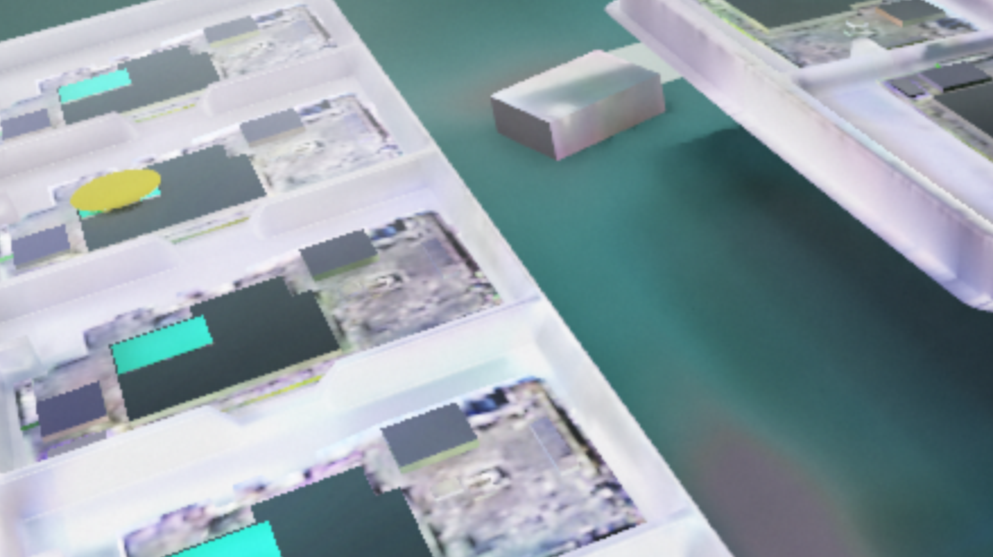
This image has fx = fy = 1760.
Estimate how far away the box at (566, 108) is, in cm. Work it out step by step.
True size ≈ 5.5 cm
Opposite edges: (506, 135), (653, 72)
Size in the image = √((653 - 506)² + (135 - 72)²) = 160 px
Depth = focal length · true size / size in the image = 1760 · 5.5 / 160 = 60.5 cm
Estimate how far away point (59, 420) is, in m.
0.344
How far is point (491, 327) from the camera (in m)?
0.346
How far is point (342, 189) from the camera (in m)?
0.409
